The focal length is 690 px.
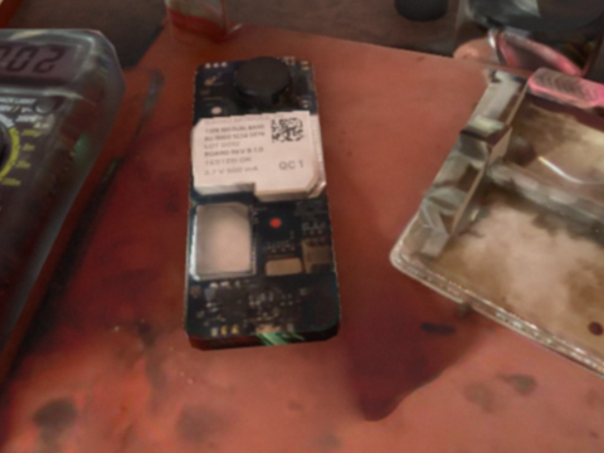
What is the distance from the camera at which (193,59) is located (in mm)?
278

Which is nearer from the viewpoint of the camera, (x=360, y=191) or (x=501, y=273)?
(x=501, y=273)

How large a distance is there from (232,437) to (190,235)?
0.211ft

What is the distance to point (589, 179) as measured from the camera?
0.726 ft

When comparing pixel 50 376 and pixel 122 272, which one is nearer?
pixel 50 376

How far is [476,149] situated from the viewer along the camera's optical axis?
0.715 feet

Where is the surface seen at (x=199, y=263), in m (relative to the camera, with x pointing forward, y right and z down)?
(0.208, -0.031, 0.011)

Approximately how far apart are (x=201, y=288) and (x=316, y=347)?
38mm

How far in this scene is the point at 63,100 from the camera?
0.225 meters

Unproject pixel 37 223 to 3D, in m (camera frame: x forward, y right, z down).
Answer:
(0.208, -0.079, -0.001)

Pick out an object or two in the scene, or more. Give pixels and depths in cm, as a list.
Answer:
- black circuit board [237, 244]: 21.1 cm

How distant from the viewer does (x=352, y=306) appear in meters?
0.205

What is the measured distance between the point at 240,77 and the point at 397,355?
115 millimetres

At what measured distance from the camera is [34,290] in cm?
21.6

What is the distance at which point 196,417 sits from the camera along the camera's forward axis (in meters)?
0.188

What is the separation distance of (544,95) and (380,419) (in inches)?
5.30

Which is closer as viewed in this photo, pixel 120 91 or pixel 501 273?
pixel 501 273

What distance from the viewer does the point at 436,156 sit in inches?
9.38
